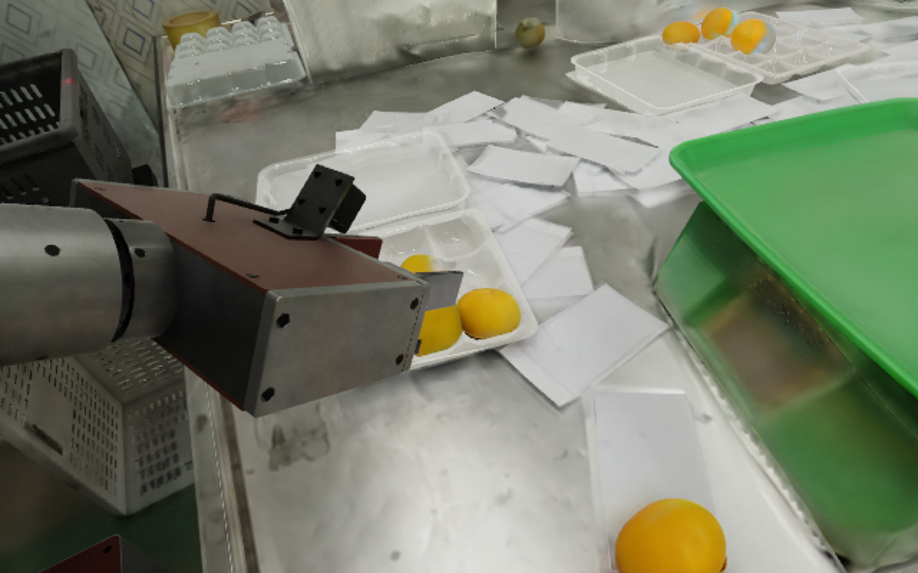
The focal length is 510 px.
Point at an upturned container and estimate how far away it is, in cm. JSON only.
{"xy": [217, 70], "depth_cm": 77.8}
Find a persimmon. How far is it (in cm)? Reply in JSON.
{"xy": [499, 308], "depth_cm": 37.6}
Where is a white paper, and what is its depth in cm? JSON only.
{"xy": [578, 111], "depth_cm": 66.6}
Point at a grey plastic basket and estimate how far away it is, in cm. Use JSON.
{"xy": [118, 467], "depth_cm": 122.6}
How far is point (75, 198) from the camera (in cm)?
23.3
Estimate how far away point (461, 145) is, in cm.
63.5
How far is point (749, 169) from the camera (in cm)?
37.1
